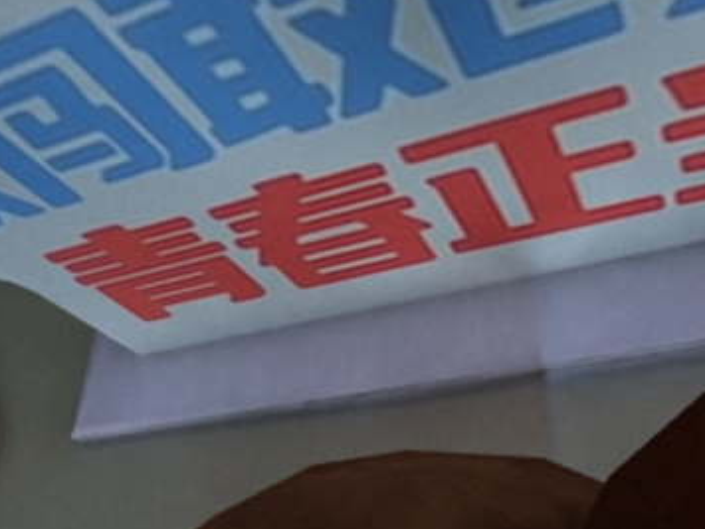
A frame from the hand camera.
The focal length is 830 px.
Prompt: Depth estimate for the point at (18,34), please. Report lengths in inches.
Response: Close to 9.1 inches.

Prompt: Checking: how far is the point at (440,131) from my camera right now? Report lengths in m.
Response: The depth is 0.248 meters.

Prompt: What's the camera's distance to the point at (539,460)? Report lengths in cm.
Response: It's about 7.4 centimeters away.

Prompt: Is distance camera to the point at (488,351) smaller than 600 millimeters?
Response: yes

